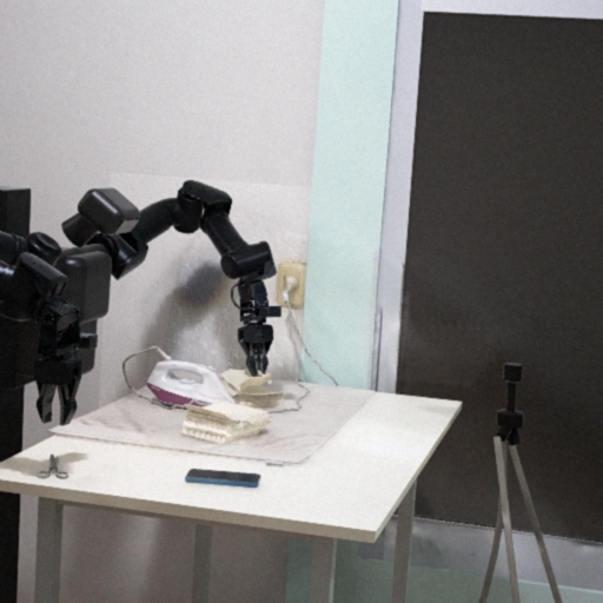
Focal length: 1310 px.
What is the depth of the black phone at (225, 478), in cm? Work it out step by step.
Physical span ≈ 15.2 cm
Edges: (186, 475), (260, 481)
Span in the image = √((260 - 186)² + (481 - 475)²) = 74 px
Depth = focal length × physical span / span in the image = 1310 × 15.2 / 74 = 269.1 cm
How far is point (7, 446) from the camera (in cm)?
328.3
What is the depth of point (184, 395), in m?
3.31
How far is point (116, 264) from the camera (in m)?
3.37
